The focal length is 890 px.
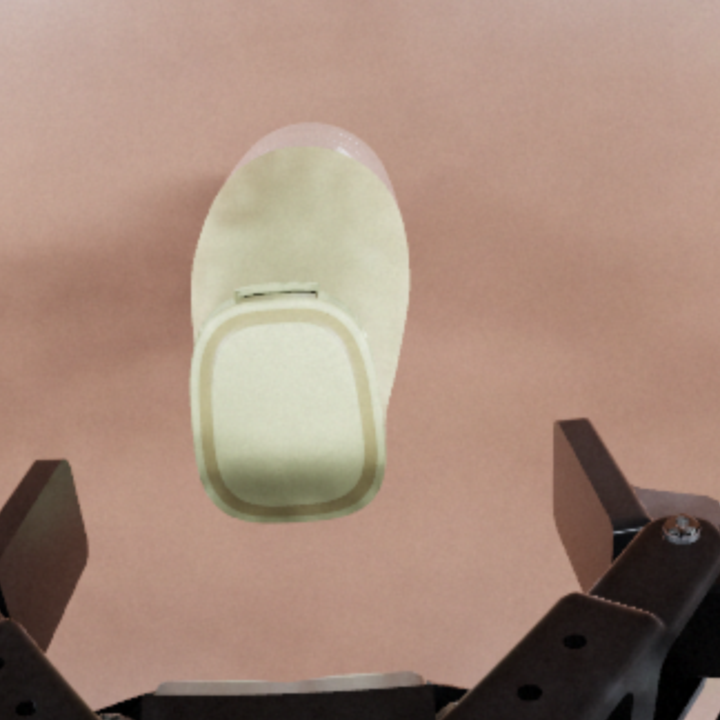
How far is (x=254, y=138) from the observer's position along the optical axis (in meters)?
0.383

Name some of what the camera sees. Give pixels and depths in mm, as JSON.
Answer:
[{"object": "green bottle", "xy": [301, 347], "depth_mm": 178}]

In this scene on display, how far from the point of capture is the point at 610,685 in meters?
0.082

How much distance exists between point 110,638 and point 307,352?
14.53 inches

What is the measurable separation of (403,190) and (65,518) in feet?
0.902

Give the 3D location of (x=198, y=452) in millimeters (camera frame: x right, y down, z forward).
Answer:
(-33, 20, 183)

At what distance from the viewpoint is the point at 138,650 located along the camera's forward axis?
48.4cm

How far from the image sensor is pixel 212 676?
492 millimetres

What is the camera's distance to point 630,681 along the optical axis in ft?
0.282

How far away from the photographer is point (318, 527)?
0.455 metres

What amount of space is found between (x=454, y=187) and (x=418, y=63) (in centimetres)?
5.9

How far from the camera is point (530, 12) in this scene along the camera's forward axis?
365 mm

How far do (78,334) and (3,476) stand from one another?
9.6cm

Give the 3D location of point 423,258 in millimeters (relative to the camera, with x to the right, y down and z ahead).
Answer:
(29, -46, 405)

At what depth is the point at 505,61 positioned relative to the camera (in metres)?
0.373
